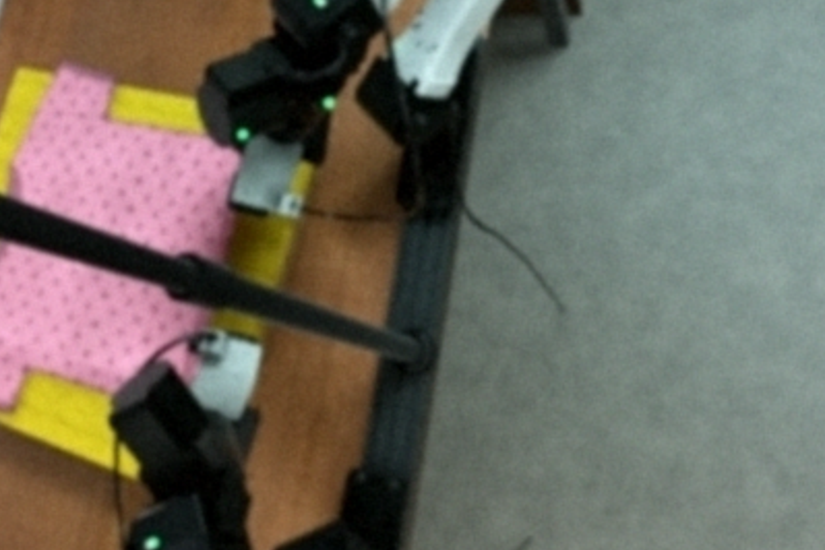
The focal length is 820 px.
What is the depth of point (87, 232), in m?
0.392
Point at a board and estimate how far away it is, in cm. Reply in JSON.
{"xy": [69, 429], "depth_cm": 97.6}
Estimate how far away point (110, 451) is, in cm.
95.0
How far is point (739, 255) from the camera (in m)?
1.530
